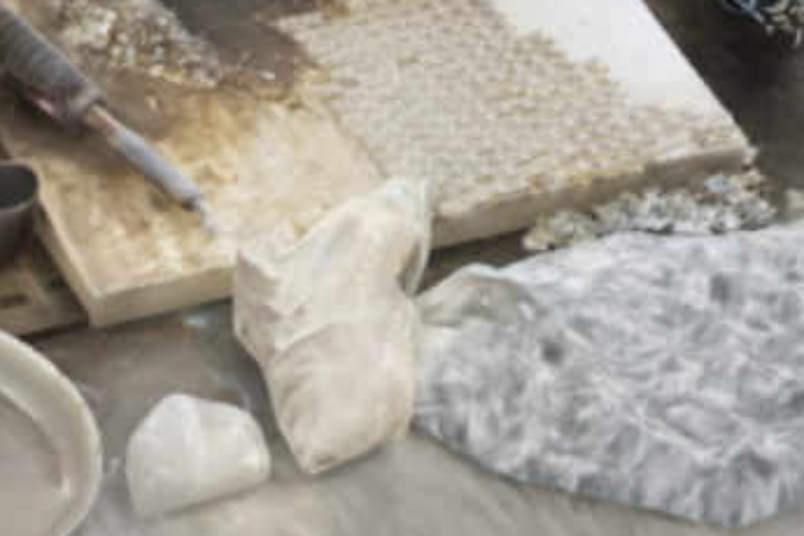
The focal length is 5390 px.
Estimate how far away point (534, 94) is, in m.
3.543
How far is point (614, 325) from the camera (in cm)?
336.8
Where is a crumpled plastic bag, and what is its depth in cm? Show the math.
Pixel: (353, 395)
Opposite edges: (317, 223), (407, 433)
Span in the image = √((407 - 317)² + (433 - 223)²) = 228 px
True span ≈ 14.9 cm
Distance = focal length · true span / span in the image = 5390 · 14.9 / 228 = 352.2 cm
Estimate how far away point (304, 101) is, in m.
3.519
